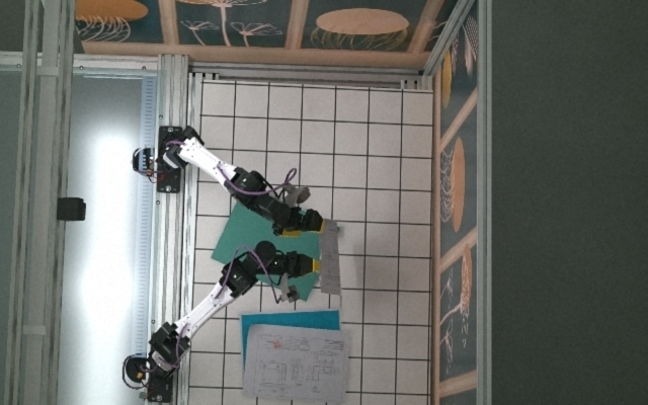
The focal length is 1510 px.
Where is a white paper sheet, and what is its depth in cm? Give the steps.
Position in the image: (313, 350)
Edge pixels: (246, 359), (347, 367)
Span in the image = √((347 − 246)² + (367 − 359)²) = 101 px
True span ≈ 29.4 cm
Distance = focal length × true span / span in the image = 1510 × 29.4 / 101 = 439.5 cm
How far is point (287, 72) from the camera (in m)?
4.580
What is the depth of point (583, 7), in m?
5.421
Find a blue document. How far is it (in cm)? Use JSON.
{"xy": [299, 317], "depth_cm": 440.6}
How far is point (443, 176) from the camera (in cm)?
431.4
